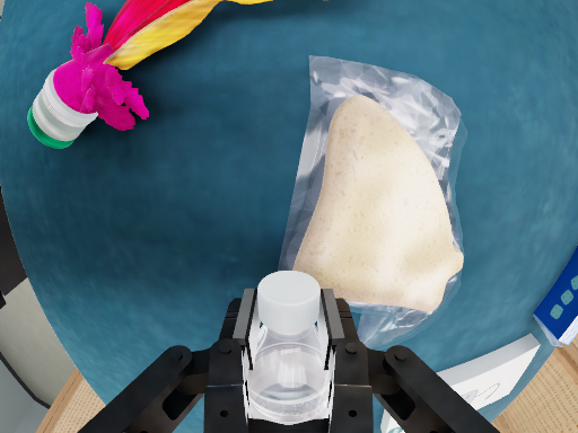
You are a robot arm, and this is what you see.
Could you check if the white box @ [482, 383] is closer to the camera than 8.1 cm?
no
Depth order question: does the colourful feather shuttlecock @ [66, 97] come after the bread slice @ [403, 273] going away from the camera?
no
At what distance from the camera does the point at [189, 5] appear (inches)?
About 3.2 in.
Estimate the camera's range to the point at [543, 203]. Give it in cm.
About 14.2 cm from the camera.
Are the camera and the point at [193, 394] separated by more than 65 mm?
yes
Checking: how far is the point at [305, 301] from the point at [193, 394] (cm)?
It's about 6.3 cm.
